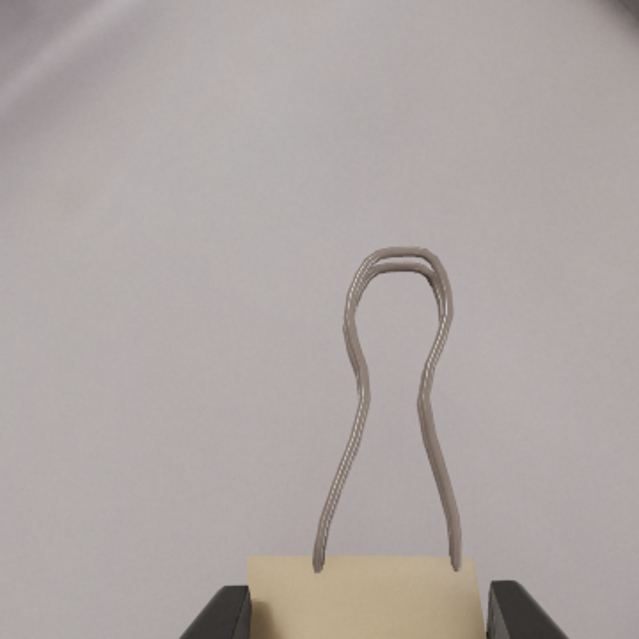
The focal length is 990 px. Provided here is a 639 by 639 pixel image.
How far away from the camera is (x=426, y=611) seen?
107 mm

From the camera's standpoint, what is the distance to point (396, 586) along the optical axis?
109mm

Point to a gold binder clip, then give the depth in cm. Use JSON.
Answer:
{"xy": [384, 636], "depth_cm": 10.5}

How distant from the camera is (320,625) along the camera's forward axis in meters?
0.11

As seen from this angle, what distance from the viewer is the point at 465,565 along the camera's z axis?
0.11 meters

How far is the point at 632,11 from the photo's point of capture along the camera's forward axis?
278mm

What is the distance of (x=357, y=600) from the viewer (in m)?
0.11

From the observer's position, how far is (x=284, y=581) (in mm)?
110
